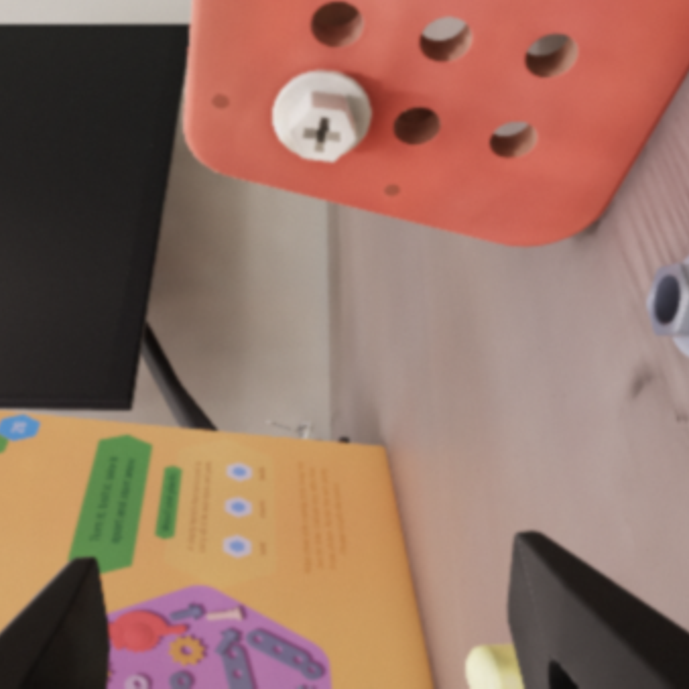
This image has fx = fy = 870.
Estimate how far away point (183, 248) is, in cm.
111.5
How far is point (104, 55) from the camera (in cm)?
112.1
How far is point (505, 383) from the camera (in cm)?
42.2
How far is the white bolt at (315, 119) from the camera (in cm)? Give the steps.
Physical size ≈ 3.3 cm
Endpoints: (287, 148), (354, 81)
Size in pixels = √((354 − 287)² + (148 − 81)²) = 95 px
Depth = focal length × physical size ÷ size in pixels = 870 × 3.3 ÷ 95 = 30.2 cm
